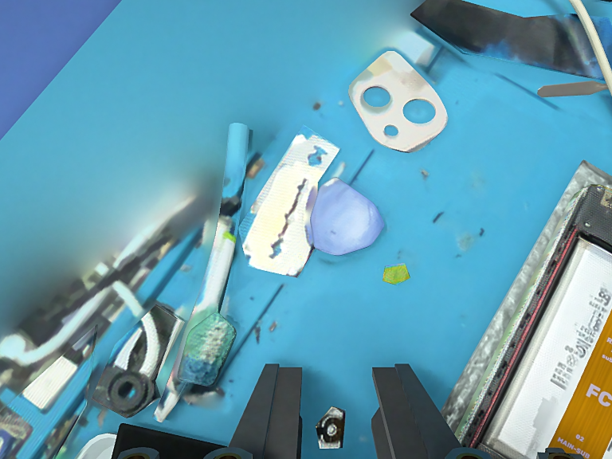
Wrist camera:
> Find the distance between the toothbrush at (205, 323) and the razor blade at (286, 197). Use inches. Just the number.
2.2
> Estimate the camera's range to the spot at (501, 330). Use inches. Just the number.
7.5
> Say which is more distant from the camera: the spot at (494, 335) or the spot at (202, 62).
spot at (202, 62)
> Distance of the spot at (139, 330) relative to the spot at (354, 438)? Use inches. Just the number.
3.3
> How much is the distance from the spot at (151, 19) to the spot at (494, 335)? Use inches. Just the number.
7.3
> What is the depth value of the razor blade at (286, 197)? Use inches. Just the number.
8.0
